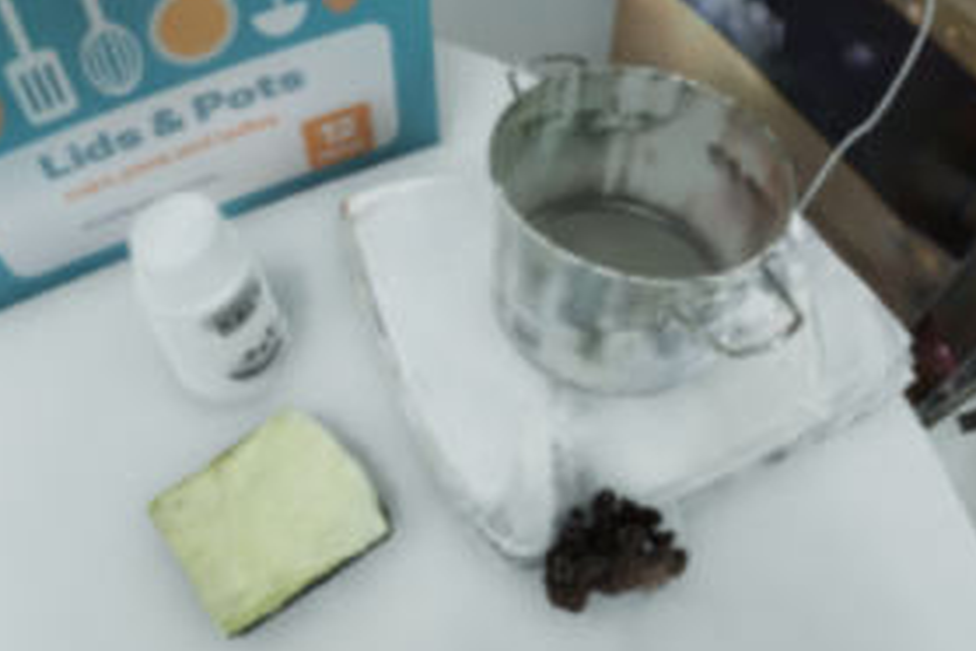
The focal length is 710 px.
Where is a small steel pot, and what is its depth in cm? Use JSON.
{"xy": [617, 215], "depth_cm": 27.8}
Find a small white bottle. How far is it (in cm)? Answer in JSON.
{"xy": [176, 250], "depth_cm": 19.2}
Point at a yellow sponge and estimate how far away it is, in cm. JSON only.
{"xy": [260, 488], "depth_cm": 19.8}
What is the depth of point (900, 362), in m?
0.232
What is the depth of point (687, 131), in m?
0.240
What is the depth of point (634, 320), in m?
0.190
